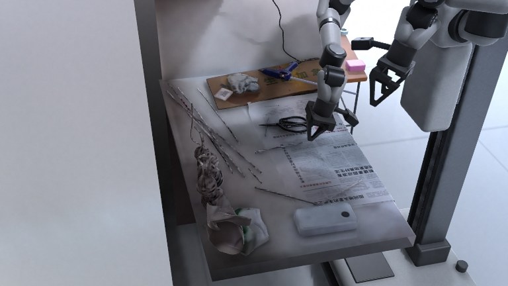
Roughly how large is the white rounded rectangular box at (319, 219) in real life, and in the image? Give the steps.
Actual span ≈ 15.3 cm
Edges: (295, 223), (355, 214)
Span in the image = sqrt((355 - 295)^2 + (223 - 214)^2) = 61 px
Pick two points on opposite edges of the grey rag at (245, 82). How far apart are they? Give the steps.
Actual span ≈ 9.7 cm
Edges: (229, 85), (257, 81)
Span in the image = sqrt((257 - 229)^2 + (85 - 81)^2) = 28 px
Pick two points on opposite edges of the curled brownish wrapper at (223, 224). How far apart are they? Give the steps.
Actual span ≈ 12.0 cm
Edges: (206, 210), (244, 242)
Span in the image = sqrt((244 - 206)^2 + (242 - 210)^2) = 50 px
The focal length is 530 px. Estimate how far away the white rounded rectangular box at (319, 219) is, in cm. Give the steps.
Distance from the camera = focal length * actual span / span in the image = 530 * 15.3 / 61 = 132.9 cm
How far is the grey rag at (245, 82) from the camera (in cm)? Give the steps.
Distance from the camera = focal length * actual span / span in the image = 530 * 9.7 / 28 = 183.6 cm
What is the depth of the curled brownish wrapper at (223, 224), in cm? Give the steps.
Distance from the camera = focal length * actual span / span in the image = 530 * 12.0 / 50 = 127.2 cm
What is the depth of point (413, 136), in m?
2.934
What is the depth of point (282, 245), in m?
1.298
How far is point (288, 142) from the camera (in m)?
1.630
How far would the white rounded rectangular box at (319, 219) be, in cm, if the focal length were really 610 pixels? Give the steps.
Distance from the camera = focal length * actual span / span in the image = 610 * 15.3 / 61 = 153.0 cm
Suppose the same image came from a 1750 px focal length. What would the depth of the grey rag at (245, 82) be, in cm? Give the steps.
Distance from the camera = focal length * actual span / span in the image = 1750 * 9.7 / 28 = 606.2 cm
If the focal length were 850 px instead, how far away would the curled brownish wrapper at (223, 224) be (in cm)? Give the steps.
Distance from the camera = focal length * actual span / span in the image = 850 * 12.0 / 50 = 204.0 cm
